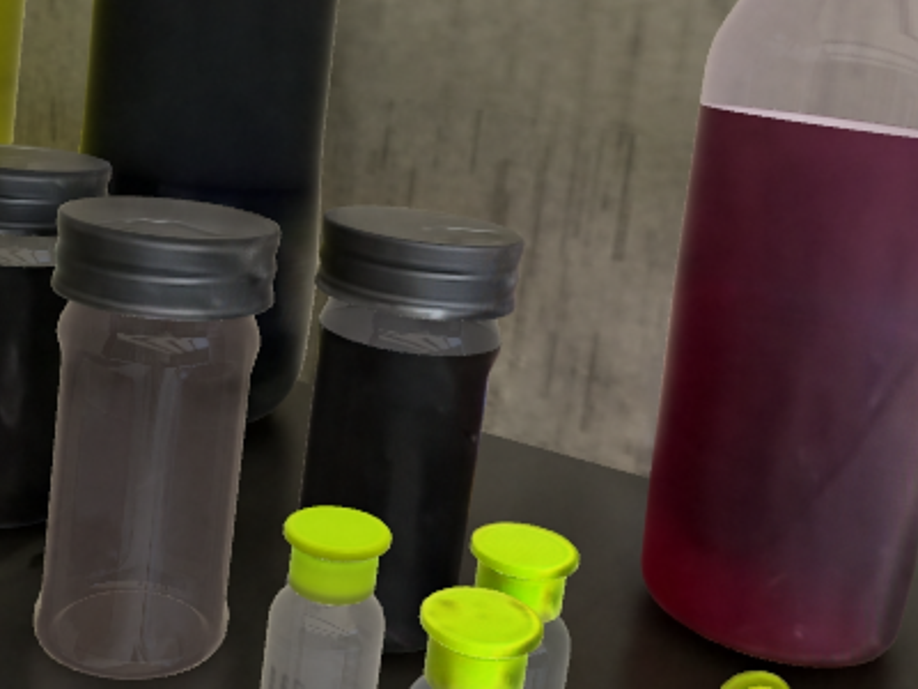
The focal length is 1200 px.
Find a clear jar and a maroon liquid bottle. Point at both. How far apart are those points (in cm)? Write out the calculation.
Clear jar: pixel (148, 421), depth ≈ 23.0 cm
Maroon liquid bottle: pixel (825, 152), depth ≈ 25.8 cm
Difference across the image ≈ 14.9 cm
Depth difference = 25.8 − 23.0 = 2.8 cm
Total distance = √(difference across the image² + depth difference²) = √(14.9² + 2.8²) = 15.2 cm
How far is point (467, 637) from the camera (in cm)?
15.4
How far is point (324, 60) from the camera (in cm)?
38.1
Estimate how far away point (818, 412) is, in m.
0.264
